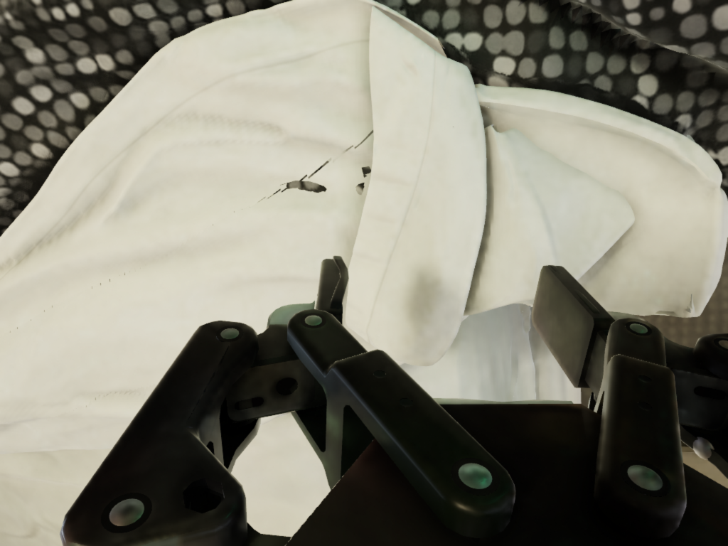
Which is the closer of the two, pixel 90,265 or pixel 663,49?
Closer: pixel 663,49
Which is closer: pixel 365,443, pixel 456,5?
Pixel 365,443, by the look of it.
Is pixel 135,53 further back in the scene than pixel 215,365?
yes
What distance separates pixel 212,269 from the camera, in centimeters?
About 25.3cm.
